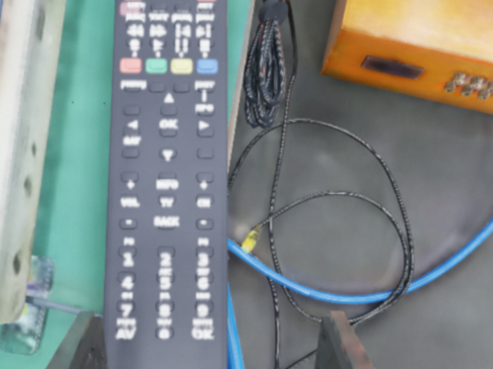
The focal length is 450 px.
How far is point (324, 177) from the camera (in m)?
0.393
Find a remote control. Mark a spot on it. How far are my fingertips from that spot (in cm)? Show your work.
Where the fingertips would meet: pixel (211, 350), depth ≈ 12.9 cm
Remote control: pixel (148, 350), depth ≈ 17.1 cm
Forward = object depth - fingertip depth = 17.1 - 12.9 = 4.2 cm
Right of the fingertips ≈ -2.4 cm
Down from the fingertips ≈ 0.9 cm
Distance = √(forward² + right² + down²) = √(4.2² + (-2.4)² + 0.9²) = 4.9 cm
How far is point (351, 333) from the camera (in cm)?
11.4
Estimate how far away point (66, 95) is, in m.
0.202
